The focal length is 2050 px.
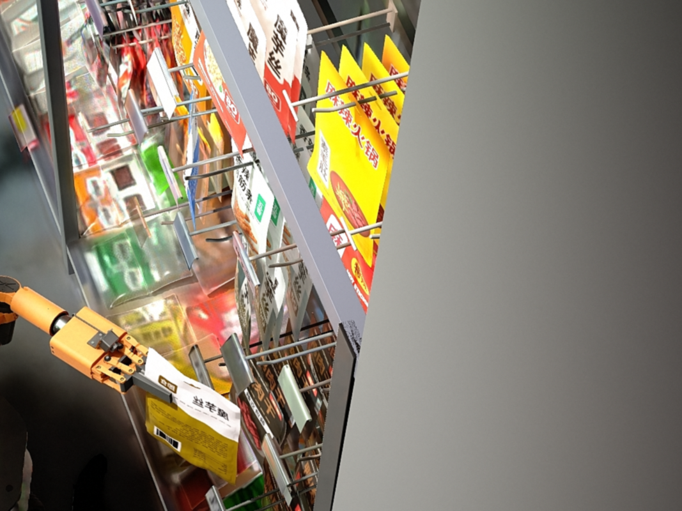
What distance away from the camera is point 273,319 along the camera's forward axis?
3181mm

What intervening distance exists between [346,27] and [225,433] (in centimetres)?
68.0

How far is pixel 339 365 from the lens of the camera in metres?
2.049

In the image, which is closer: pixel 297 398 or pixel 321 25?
pixel 297 398

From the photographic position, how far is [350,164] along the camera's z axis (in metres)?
2.559

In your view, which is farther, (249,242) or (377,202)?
(249,242)

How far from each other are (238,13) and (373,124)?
0.232m

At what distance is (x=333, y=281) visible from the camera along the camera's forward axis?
202.2cm

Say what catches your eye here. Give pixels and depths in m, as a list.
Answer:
- metal display hook rack (326, 282): 2.021 m

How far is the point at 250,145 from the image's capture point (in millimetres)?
2890

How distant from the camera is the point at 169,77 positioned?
280.1cm

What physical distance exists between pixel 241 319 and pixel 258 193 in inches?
18.44

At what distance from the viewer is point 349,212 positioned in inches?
103.98

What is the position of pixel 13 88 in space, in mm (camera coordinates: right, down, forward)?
(-671, -342, 4191)

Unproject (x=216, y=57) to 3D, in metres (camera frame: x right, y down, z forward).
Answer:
(-0.132, -0.210, 2.178)

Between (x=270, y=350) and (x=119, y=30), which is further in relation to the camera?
(x=119, y=30)

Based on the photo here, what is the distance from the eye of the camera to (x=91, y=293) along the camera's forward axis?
397.6cm

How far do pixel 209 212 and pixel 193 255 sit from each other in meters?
0.456
